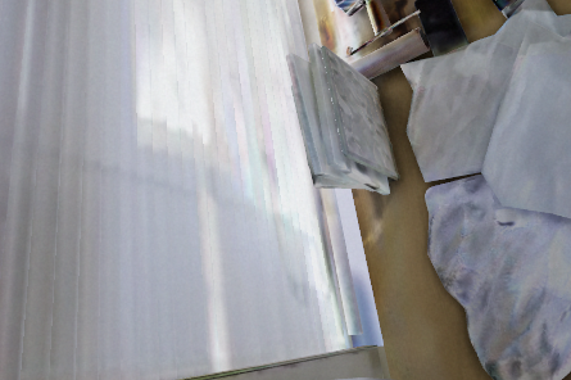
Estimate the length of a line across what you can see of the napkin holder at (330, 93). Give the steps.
Physical size ≈ 18.9 cm
Edge pixels: (322, 46), (358, 188)
Apparent size = sqrt((358 - 322)^2 + (188 - 46)^2) = 146 px
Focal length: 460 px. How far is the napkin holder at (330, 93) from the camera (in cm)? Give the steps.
Distance = focal length * physical size / apparent size = 460 * 18.9 / 146 = 59.5 cm
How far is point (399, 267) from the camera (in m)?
0.624
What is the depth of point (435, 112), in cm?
62.4
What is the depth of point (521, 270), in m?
0.497
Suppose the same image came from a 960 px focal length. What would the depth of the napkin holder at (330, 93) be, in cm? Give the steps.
Distance = focal length * physical size / apparent size = 960 * 18.9 / 146 = 124.3 cm
